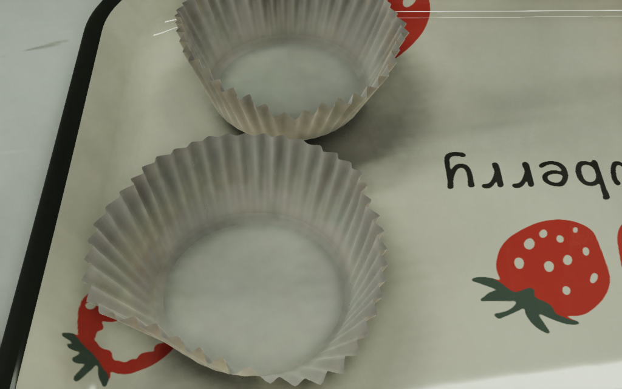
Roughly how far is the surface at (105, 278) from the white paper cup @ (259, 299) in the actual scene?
It's about 4.7 cm.
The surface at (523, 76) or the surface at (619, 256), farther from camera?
The surface at (523, 76).
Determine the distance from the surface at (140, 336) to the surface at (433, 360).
Roughly 8.2 cm.
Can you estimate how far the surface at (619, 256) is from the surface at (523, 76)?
~8.4 cm
